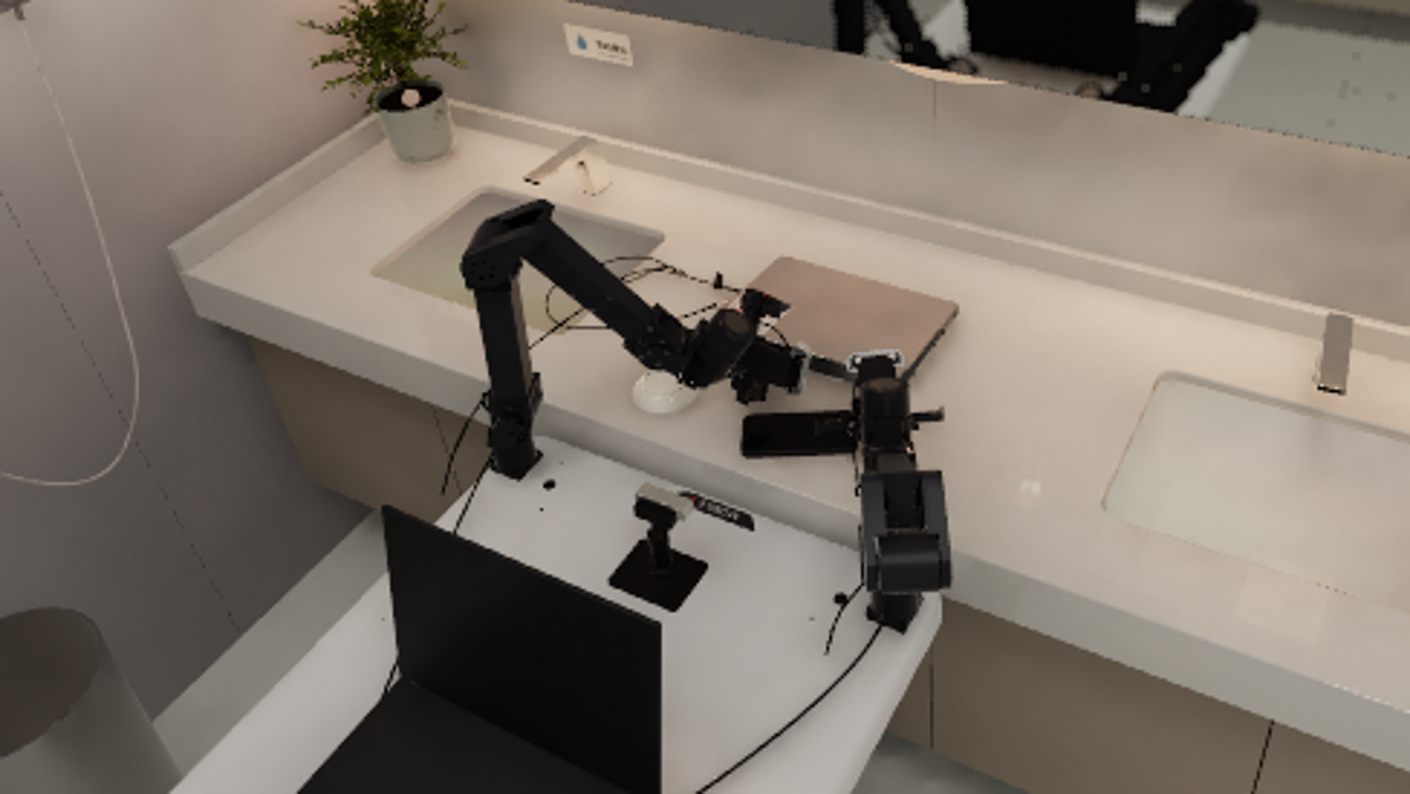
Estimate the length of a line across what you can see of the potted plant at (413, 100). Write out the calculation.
Physical size: about 32.3 cm
Opposite edges: (363, 3), (442, 155)
Size in the image = sqrt((442 - 363)^2 + (155 - 3)^2) = 171 px
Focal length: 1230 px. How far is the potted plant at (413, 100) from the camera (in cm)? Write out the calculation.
Distance from the camera = focal length * physical size / size in the image = 1230 * 32.3 / 171 = 232.3 cm
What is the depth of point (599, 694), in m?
1.32
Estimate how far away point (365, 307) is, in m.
2.05
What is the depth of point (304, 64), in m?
2.31
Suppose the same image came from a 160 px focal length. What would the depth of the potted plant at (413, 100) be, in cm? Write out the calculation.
Distance from the camera = focal length * physical size / size in the image = 160 * 32.3 / 171 = 30.2 cm
